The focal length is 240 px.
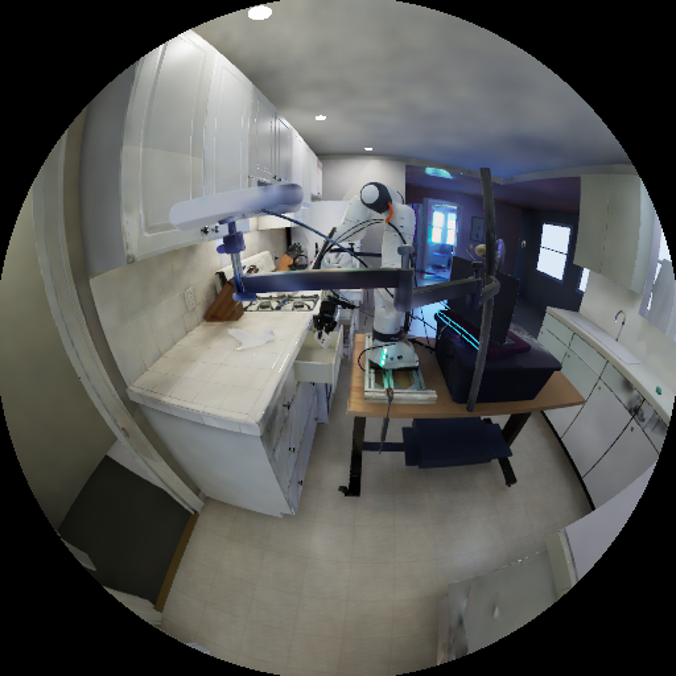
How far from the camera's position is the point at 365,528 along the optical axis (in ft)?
3.29

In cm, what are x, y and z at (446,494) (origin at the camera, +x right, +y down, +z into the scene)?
(68.3, 98.2, 114.4)

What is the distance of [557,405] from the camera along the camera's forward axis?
0.71 meters

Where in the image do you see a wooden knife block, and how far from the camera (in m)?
(223, 301), 1.138 m

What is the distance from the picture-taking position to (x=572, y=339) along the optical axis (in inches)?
48.83

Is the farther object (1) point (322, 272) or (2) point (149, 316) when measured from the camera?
(2) point (149, 316)

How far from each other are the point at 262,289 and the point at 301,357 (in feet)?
3.15

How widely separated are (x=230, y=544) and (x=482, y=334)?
155.5 centimetres

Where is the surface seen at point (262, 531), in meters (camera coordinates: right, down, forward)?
(-0.423, 1.078, 0.957)

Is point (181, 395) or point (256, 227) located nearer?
point (181, 395)

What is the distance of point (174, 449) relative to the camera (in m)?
0.83

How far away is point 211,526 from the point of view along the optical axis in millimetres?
924

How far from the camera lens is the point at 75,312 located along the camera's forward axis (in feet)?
1.36

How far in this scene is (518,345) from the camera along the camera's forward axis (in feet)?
2.36

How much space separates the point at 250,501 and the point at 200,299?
3.716ft

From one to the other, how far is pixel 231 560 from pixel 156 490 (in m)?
0.73

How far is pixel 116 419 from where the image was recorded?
0.58 m

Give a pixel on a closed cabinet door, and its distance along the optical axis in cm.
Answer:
[156,161], 39.3 cm
